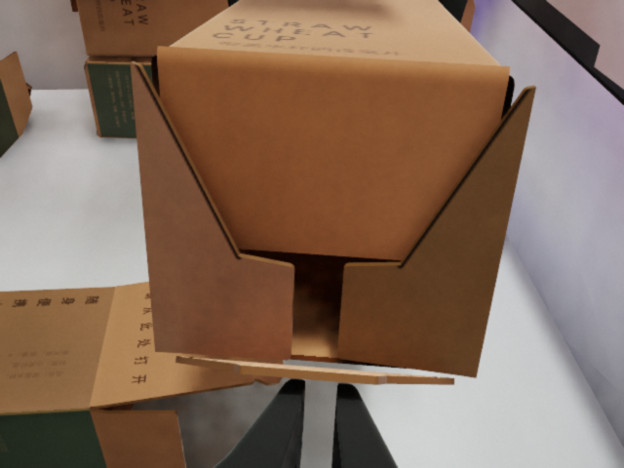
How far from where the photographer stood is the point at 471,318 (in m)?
0.13

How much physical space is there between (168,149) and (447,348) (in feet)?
0.23

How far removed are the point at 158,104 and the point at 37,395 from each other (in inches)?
6.01

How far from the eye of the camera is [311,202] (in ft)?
0.39

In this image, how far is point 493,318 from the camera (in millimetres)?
345

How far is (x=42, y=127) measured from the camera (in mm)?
501

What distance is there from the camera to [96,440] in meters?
0.23

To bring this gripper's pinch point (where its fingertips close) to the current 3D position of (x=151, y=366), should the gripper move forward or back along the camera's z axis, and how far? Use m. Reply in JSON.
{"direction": "forward", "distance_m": 0.113}

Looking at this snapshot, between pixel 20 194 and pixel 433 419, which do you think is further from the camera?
pixel 20 194

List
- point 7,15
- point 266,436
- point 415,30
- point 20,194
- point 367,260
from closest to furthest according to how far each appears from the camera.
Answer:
1. point 266,436
2. point 415,30
3. point 367,260
4. point 20,194
5. point 7,15

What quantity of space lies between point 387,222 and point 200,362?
46 millimetres

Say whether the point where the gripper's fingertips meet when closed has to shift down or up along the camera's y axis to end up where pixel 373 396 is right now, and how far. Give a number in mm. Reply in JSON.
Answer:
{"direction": "down", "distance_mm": 46}

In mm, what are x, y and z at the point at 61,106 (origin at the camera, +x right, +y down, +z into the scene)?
(-212, -108, 530)

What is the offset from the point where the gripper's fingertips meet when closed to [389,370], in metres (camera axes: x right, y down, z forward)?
(0.038, 0.036, 0.199)

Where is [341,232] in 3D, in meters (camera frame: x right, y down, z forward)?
(0.006, 0.000, 0.121)

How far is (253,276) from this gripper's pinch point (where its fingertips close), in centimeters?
2.8

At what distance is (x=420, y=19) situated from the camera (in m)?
0.16

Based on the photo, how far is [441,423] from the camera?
29.0 centimetres

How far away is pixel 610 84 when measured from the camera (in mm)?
282

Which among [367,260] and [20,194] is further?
[20,194]

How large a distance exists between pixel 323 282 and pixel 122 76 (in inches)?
13.69

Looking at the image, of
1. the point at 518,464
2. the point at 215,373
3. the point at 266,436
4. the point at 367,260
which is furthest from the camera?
the point at 518,464

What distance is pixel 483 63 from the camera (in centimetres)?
11.4

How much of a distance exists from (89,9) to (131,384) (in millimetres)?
303

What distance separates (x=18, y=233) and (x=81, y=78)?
0.21 meters

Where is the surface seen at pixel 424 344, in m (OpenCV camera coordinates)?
(0.023, 0.023, 0.129)

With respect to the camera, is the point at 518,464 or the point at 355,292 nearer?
the point at 355,292
